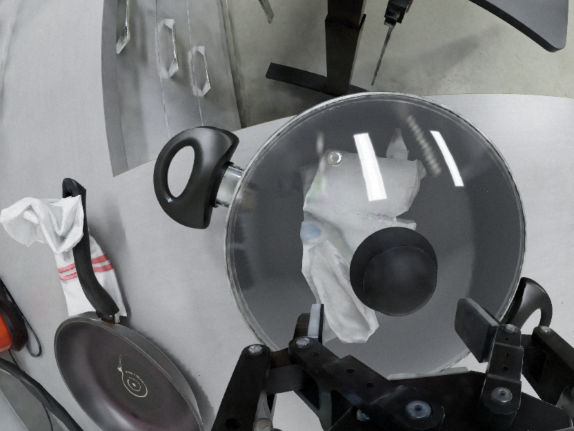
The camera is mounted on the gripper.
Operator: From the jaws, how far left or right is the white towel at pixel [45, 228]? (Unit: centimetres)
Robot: Left 29.7 centimetres.
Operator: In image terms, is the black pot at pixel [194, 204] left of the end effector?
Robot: Yes.
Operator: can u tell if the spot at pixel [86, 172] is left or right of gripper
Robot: Left.
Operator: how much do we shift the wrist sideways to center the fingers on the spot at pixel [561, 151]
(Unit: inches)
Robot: Right 11.0 inches.
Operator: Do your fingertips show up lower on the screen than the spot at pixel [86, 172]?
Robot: Yes.
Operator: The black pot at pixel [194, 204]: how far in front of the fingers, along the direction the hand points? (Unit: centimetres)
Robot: 5.1 centimetres.
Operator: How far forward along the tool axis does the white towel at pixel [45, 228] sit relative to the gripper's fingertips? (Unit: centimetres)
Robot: 1.9 centimetres.
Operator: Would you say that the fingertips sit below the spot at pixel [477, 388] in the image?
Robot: No.
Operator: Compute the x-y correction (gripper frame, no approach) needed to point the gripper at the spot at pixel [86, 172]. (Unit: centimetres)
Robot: Left 38.1 centimetres, up 10.9 centimetres.
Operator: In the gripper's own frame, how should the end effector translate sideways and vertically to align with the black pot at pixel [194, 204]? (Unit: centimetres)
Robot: Left 13.9 centimetres, up 5.9 centimetres.
